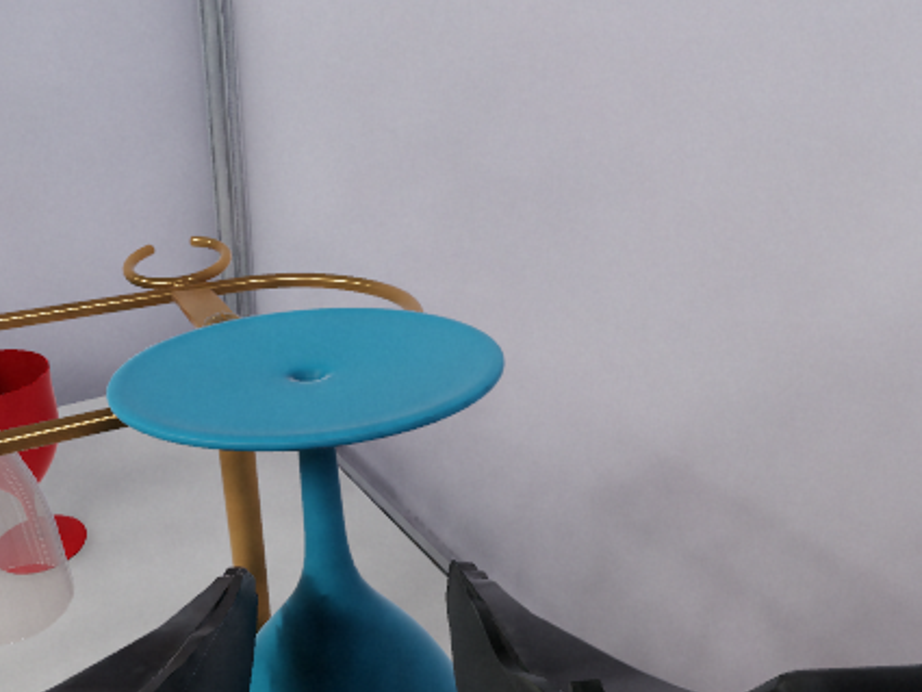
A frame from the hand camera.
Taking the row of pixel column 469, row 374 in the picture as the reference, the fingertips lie below it.
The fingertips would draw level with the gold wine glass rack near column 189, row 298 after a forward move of 89 millimeters.
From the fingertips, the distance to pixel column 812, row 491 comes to 296 millimeters.
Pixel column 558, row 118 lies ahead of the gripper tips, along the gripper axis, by 339 millimeters.
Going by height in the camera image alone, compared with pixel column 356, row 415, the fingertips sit lower.
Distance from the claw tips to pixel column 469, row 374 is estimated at 46 millimeters.
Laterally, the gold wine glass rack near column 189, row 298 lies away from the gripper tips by 46 millimeters left.
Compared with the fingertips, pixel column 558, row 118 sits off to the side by 127 millimeters right.
